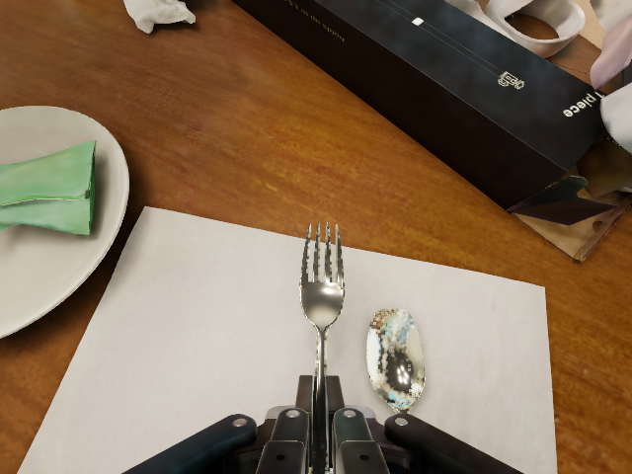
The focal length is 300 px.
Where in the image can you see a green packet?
[69, 204]

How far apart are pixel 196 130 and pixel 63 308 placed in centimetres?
19.7

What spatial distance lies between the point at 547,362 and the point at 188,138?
0.368 m

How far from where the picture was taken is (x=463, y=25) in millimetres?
259

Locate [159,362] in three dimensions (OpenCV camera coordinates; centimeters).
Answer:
(-11.9, 9.5, 22.8)

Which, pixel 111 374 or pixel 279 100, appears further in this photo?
pixel 279 100

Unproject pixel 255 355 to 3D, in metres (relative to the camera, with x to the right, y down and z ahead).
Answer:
(-0.046, 0.090, 0.229)

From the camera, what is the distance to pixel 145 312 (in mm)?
242

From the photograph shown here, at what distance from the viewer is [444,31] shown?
256mm

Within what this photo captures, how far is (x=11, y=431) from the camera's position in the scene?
0.704ft

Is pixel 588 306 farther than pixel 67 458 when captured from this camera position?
Yes

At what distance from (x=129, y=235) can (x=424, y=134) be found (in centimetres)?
28.2

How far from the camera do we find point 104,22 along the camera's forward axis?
37.3cm

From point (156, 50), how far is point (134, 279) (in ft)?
0.905

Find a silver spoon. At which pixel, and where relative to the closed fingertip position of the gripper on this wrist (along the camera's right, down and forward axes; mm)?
(398, 376), offset (58, 20, 63)

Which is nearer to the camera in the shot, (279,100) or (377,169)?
(377,169)

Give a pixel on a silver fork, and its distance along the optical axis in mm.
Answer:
(327, 303), 176 mm

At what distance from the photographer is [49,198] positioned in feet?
0.811

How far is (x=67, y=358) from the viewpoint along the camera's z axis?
0.232m

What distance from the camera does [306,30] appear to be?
0.312 metres
